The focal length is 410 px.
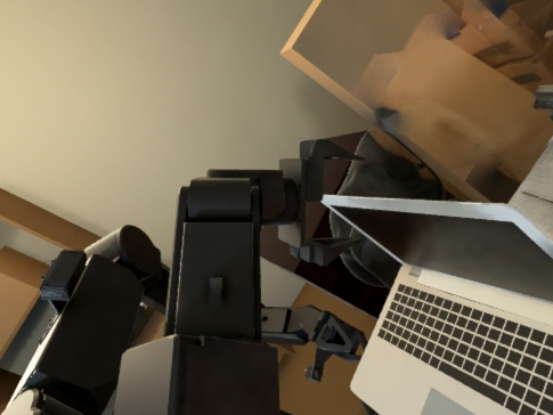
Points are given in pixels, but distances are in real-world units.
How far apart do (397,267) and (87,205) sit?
1.692 m

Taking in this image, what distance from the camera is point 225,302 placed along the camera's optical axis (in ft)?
1.087

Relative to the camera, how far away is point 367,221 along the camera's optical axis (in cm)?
67.2

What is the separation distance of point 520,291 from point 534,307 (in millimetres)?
25

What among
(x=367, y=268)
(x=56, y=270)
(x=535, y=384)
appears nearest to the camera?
(x=535, y=384)

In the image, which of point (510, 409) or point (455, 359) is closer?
point (510, 409)

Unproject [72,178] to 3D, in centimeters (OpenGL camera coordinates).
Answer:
(-105.2, 15.1, -208.2)

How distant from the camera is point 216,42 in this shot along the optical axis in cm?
212.3

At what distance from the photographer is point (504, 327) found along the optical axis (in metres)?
0.576

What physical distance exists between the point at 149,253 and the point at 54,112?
1.497 m

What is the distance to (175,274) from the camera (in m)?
0.346

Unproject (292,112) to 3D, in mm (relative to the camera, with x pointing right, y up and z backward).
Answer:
(90, 547, -2328)

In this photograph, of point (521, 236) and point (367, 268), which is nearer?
point (521, 236)

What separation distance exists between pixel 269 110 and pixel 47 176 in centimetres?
121.4

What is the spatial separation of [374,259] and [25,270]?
1713 mm

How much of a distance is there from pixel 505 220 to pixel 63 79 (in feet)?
6.928

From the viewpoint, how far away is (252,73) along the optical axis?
7.263 ft

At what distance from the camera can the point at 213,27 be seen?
210.2 cm

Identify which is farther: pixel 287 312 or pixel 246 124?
pixel 246 124

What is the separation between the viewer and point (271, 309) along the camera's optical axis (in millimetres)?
1033

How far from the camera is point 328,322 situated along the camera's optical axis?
84.1 centimetres

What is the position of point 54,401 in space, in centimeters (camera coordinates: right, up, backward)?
(-28.6, -24.9, -53.1)

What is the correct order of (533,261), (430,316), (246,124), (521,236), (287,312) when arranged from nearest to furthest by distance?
(521,236), (533,261), (430,316), (287,312), (246,124)
